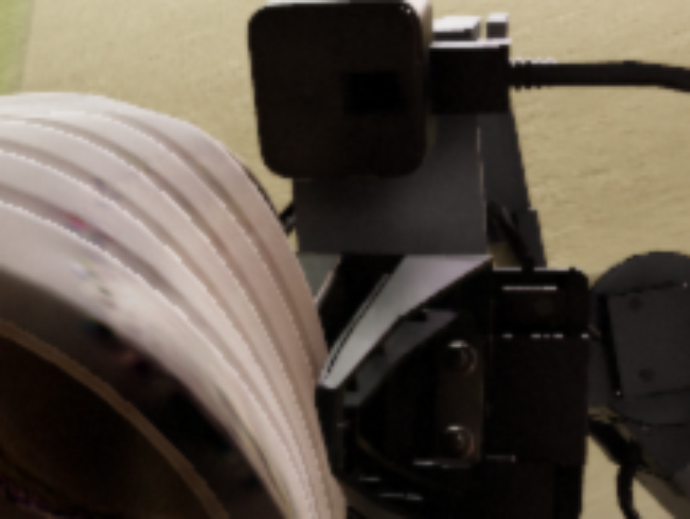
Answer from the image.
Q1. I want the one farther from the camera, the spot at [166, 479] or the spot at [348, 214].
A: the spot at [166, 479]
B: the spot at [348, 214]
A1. B: the spot at [348, 214]

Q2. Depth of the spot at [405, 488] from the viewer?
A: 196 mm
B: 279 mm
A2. A: 196 mm

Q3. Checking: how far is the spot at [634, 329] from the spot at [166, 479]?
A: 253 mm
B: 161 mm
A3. B: 161 mm

